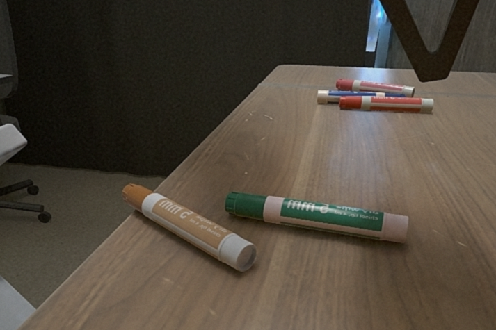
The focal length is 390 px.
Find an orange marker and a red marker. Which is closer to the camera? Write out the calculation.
Orange marker: pixel (246, 253), depth ~ 22.1 cm
Red marker: pixel (384, 102), depth ~ 51.1 cm
Depths: 22.1 < 51.1
Closer to the camera: orange marker
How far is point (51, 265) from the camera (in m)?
1.63
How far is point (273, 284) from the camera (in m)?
0.21
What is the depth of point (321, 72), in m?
0.76
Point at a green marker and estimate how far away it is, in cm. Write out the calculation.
Pixel: (289, 213)
Endpoints: (263, 209), (407, 229)
Span in the image = sqrt((407 - 263)**2 + (229 - 209)**2) = 145 px
Real span ~ 9.1 cm
Distance = focal length * real span / span in the image = 390 * 9.1 / 145 = 24.5 cm
